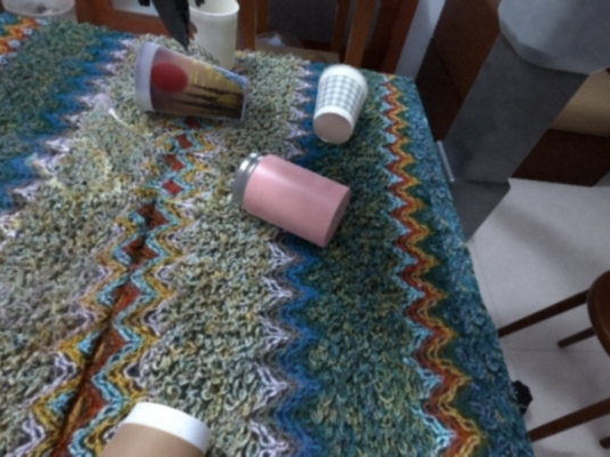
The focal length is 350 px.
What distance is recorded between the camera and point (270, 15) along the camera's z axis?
1871 mm

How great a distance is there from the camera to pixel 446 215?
42.6 cm

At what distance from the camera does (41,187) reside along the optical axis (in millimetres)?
384

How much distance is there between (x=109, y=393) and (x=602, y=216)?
1.949 meters

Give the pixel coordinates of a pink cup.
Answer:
(280,181)

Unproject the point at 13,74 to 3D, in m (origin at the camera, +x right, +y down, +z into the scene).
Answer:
(-0.384, -0.203, 0.491)

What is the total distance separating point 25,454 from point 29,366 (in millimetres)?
62

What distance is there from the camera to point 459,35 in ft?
4.881

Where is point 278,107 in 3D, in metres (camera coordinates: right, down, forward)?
(-0.037, -0.178, 0.520)

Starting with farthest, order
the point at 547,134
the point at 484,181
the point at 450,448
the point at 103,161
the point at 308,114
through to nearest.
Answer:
the point at 547,134
the point at 484,181
the point at 308,114
the point at 103,161
the point at 450,448

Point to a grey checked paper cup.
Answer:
(351, 86)

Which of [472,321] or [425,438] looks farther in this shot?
[472,321]

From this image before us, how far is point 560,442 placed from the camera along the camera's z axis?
91.4 cm

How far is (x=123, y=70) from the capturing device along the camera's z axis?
0.528 metres

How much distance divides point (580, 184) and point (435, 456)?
1870 mm

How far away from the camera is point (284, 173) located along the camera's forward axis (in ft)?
1.124

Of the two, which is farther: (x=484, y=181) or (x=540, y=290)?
(x=540, y=290)

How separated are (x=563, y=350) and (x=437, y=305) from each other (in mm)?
1069

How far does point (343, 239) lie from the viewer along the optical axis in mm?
384
